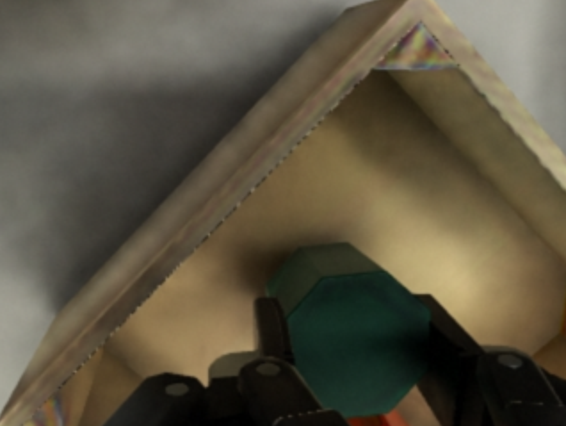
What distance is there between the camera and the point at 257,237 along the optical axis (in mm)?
185

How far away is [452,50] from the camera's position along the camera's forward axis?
0.394 ft

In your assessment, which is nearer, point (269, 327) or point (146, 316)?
point (269, 327)

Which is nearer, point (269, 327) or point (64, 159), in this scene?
point (269, 327)

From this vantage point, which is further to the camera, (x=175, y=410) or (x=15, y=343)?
(x=15, y=343)

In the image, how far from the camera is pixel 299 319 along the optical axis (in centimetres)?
14.6

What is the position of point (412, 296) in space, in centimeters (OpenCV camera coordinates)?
(3.1, 2.1, 14.8)

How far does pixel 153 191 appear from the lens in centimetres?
18.2

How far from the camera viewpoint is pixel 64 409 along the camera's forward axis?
5.32 inches

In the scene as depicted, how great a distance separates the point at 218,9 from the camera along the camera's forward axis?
0.171 metres

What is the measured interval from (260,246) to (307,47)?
0.061 m

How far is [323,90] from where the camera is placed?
0.119 m

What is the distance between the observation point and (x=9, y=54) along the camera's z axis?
0.549ft

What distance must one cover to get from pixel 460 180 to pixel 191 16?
0.307 feet

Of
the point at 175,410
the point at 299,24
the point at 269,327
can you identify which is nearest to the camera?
the point at 175,410

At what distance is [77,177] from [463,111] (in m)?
0.110

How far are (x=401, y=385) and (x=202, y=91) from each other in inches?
3.88

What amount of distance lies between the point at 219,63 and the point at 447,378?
0.345ft

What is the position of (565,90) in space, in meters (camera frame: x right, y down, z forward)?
(0.085, -0.037, 0.190)

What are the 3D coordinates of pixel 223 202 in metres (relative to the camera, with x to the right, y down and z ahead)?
(-0.012, -0.002, 0.123)

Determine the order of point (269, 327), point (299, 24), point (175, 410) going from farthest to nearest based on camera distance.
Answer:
point (299, 24)
point (269, 327)
point (175, 410)

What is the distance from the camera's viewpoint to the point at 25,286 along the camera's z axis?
18.5 centimetres

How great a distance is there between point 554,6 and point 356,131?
0.067m
